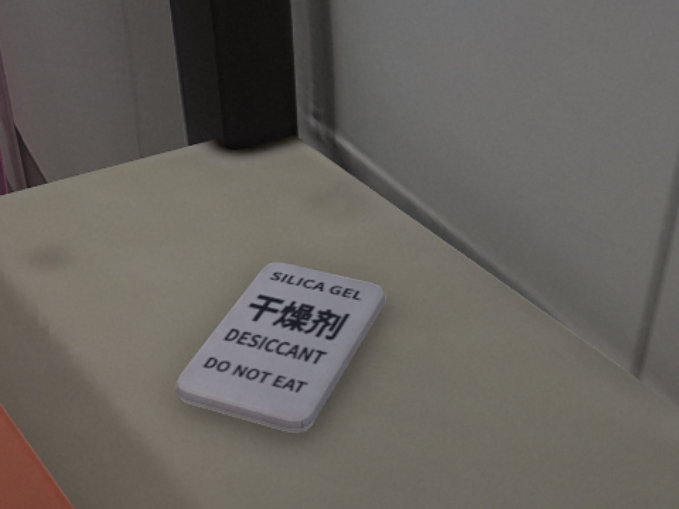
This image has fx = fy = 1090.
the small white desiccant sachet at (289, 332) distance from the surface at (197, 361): 2 cm.
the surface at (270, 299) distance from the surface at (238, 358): 2 cm.
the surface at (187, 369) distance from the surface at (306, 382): 2 cm.
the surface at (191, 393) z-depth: 20 cm.
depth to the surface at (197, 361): 21 cm.
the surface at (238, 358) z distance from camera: 21 cm.
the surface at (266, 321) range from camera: 22 cm.
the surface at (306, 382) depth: 20 cm.
